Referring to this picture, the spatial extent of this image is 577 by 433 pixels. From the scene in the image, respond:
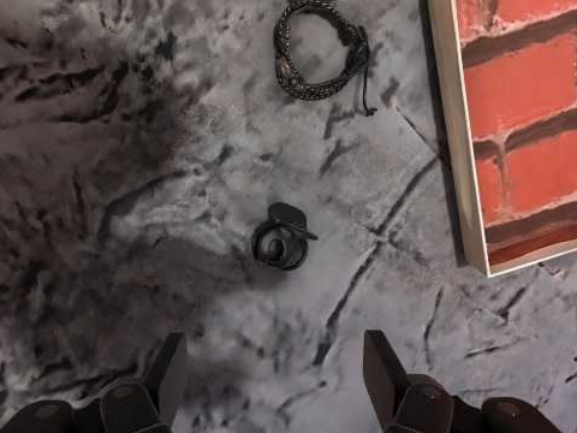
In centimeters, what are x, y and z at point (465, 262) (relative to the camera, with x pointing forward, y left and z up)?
(38.7, -16.9, -4.4)

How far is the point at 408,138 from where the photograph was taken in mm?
338

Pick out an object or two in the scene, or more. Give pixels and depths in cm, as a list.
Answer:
- black braided bracelet (363,47): 29.2 cm

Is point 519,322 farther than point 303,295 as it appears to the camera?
Yes

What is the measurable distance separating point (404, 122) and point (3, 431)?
0.318 meters

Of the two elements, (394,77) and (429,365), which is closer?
(394,77)

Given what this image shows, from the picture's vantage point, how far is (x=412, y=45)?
31.2 centimetres

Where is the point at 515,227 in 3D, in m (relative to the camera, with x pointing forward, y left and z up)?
(0.372, -0.207, -0.010)

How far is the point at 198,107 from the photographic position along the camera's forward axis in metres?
0.302

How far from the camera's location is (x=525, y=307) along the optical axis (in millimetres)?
411

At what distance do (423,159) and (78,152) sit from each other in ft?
0.930

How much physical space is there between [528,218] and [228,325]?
289 millimetres

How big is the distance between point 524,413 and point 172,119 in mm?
279

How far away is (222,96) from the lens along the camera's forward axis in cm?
30.2

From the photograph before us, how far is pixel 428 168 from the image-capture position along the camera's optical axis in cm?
35.0

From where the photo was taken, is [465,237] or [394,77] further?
[465,237]

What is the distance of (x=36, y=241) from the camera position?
0.318 m

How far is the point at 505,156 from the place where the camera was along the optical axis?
1.141 feet
